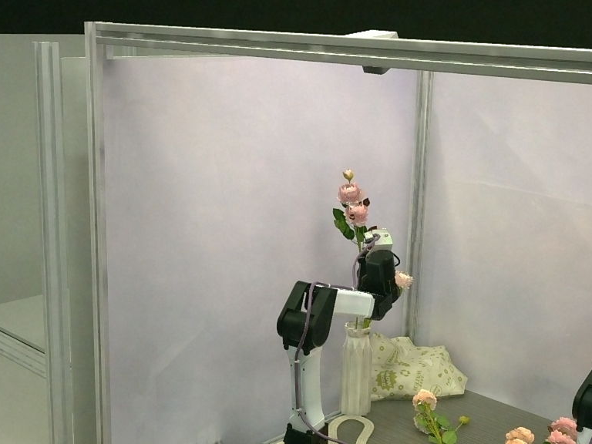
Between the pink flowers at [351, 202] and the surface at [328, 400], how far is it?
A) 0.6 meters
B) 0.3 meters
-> A
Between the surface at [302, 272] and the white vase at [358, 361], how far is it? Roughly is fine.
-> 0.3 meters
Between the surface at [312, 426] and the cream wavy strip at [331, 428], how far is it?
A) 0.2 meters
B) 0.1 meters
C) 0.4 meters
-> C
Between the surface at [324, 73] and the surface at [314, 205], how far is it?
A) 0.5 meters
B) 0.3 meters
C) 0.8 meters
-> B
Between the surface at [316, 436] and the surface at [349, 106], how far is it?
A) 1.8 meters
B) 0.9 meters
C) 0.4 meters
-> B
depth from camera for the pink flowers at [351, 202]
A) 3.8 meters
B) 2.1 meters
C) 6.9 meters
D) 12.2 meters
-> B
